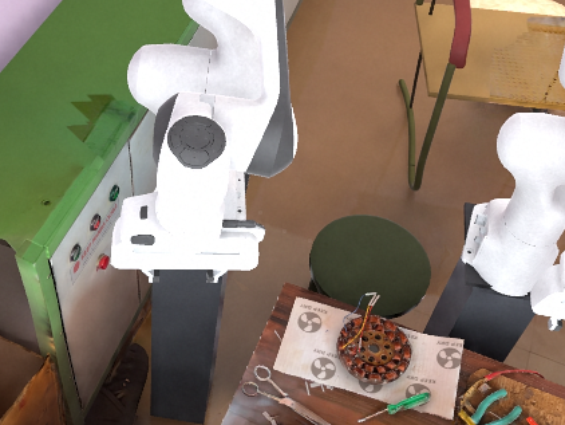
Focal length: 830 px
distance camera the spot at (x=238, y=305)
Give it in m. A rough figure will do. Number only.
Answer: 2.4
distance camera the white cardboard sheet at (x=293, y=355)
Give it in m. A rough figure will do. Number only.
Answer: 1.4
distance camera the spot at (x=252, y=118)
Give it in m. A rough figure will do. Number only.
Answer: 1.1
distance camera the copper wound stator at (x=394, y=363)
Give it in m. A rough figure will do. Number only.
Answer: 1.4
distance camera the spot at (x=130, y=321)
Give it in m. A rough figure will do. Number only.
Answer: 2.1
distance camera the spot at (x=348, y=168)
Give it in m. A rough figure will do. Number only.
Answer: 2.8
